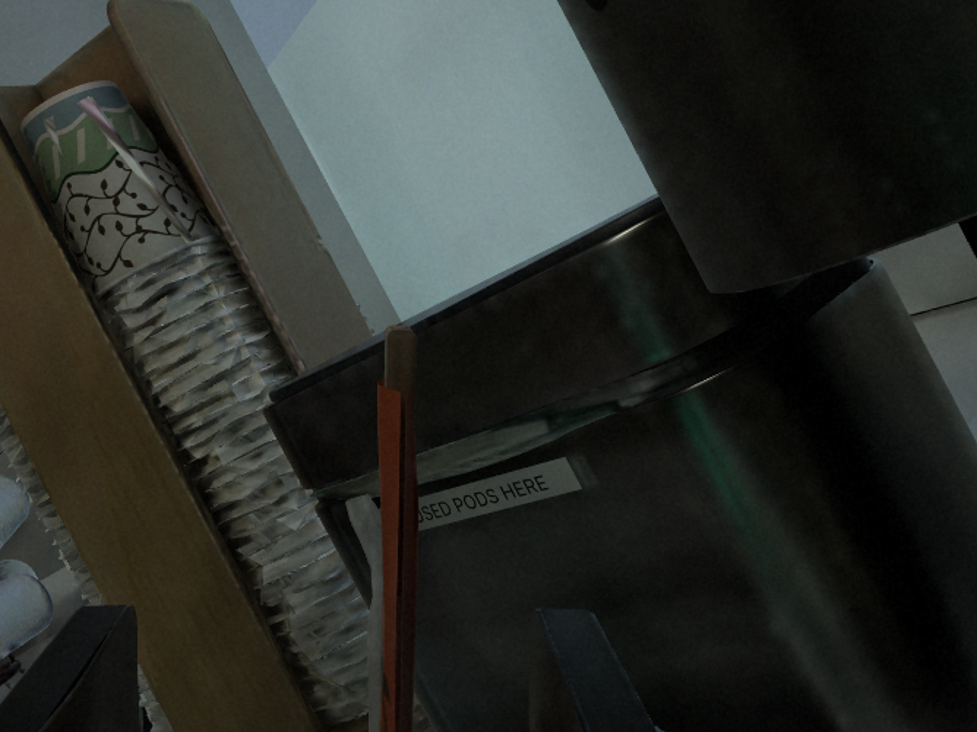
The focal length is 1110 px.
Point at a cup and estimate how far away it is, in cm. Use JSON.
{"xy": [75, 181], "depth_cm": 61.3}
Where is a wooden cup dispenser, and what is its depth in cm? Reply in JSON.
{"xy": [108, 501], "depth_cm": 63.2}
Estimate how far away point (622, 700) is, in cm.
10.0
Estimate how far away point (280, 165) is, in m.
0.703
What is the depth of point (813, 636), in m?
0.309
